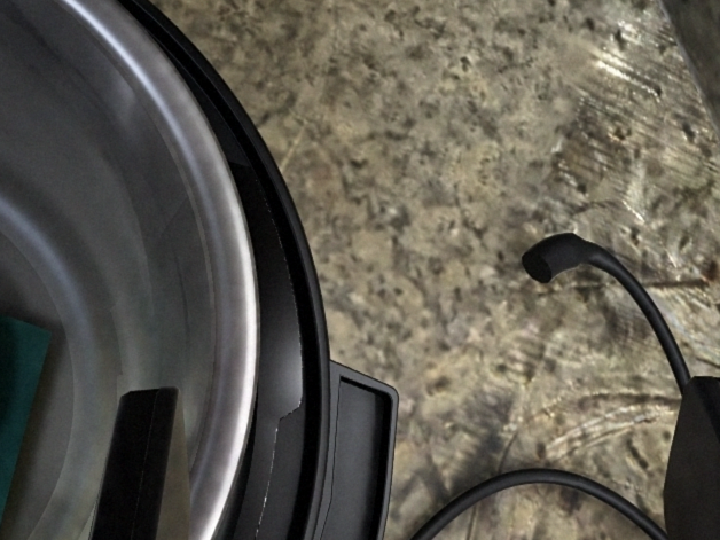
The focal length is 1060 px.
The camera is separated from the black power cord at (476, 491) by 455 mm.
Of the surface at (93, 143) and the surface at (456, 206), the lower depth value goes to the surface at (93, 143).
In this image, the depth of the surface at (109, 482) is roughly 106 mm.
